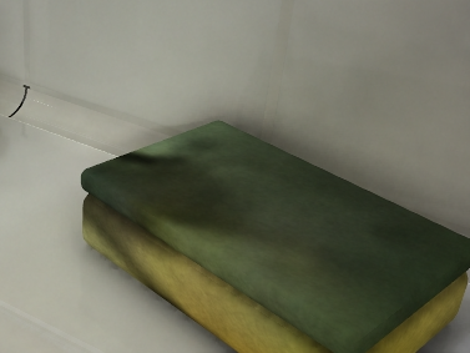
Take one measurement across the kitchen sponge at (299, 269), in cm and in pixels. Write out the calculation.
Actual span ≈ 10.8 cm
Edges: (86, 168), (435, 334)
Span in pixels = √((435 − 86)² + (334 − 168)²) = 386 px
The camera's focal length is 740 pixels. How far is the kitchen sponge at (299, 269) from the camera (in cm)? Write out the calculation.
Depth = focal length × actual span ÷ span in pixels = 740 × 10.8 ÷ 386 = 20.7 cm
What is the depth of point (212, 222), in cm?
20.4
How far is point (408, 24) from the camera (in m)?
0.225
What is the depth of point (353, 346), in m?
0.167
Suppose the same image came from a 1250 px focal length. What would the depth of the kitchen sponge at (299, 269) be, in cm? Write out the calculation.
Depth = focal length × actual span ÷ span in pixels = 1250 × 10.8 ÷ 386 = 35.0 cm
